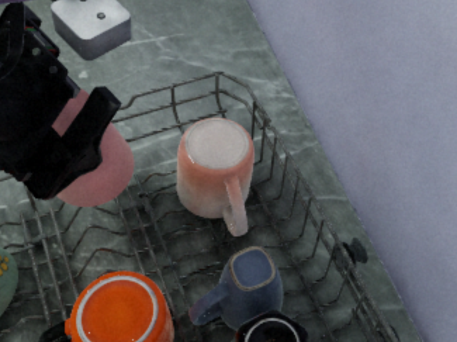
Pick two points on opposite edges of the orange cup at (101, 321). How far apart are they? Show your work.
Real size: about 9.8 cm
Edges: (61, 321), (172, 321)
Apparent size = 172 - 61 = 111 px
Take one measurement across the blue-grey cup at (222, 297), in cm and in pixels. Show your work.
Real size: about 9.9 cm
Edges: (188, 313), (278, 272)
Apparent size = sqrt((278 - 188)^2 + (313 - 272)^2) = 99 px
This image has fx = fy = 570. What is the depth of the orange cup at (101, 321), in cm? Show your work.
Depth = focal length * real size / apparent size = 570 * 9.8 / 111 = 50.3 cm
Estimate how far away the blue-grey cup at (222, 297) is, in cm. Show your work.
Depth = focal length * real size / apparent size = 570 * 9.9 / 99 = 57.0 cm
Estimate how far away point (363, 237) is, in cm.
69.4
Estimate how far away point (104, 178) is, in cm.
54.9
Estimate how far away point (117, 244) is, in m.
0.65
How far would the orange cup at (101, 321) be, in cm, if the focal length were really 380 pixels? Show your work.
Depth = focal length * real size / apparent size = 380 * 9.8 / 111 = 33.5 cm
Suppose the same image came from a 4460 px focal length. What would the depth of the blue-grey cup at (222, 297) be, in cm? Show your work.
Depth = focal length * real size / apparent size = 4460 * 9.9 / 99 = 446.0 cm
